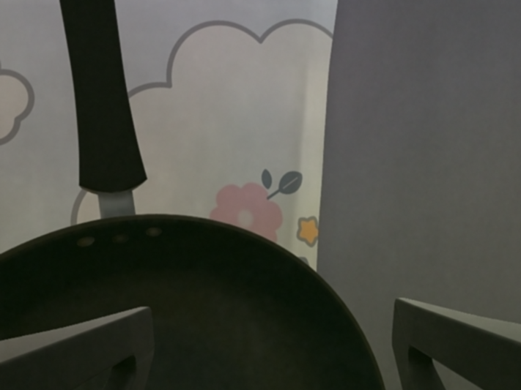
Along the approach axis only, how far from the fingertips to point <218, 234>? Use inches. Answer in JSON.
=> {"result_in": 6.0}
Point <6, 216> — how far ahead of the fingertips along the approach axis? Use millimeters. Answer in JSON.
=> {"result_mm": 324}
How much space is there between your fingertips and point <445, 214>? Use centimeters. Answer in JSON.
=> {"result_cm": 26.8}
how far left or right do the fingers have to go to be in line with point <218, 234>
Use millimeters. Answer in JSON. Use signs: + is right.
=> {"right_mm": -37}
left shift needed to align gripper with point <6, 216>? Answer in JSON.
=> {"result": true}
